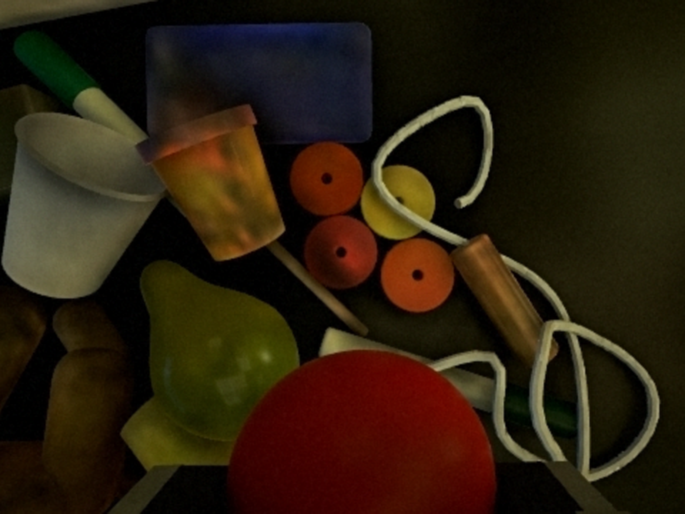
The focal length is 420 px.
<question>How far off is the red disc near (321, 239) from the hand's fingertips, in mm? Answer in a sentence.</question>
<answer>The red disc near (321, 239) lies roughly 135 millimetres from the fingertips.</answer>
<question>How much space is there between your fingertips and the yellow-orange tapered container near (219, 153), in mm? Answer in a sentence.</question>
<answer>The gap between the jaw tips and the yellow-orange tapered container near (219, 153) is about 128 millimetres.</answer>
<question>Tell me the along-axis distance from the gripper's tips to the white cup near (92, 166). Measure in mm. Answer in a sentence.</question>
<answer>The gripper's remaining advance to be level with the white cup near (92, 166) is 115 millimetres.</answer>
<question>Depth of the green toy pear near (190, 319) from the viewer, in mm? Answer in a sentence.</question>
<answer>Measured from the camera, the green toy pear near (190, 319) is 165 millimetres away.</answer>
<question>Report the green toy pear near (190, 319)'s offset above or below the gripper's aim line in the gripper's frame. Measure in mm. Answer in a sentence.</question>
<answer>From the hand camera's perspective, the green toy pear near (190, 319) is offset from the gripper centerline by 20 millimetres up.</answer>
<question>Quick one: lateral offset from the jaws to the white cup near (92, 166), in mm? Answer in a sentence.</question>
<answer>The side-to-side move that centers the gripper on the white cup near (92, 166) is 127 millimetres to the left.</answer>
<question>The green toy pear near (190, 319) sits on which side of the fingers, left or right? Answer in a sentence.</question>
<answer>The side of the gripper that the green toy pear near (190, 319) is on is the left.</answer>
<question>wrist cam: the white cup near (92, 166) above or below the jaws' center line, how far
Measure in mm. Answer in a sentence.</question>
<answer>From the hand camera's perspective, the white cup near (92, 166) is offset from the gripper centerline by 86 millimetres up.</answer>
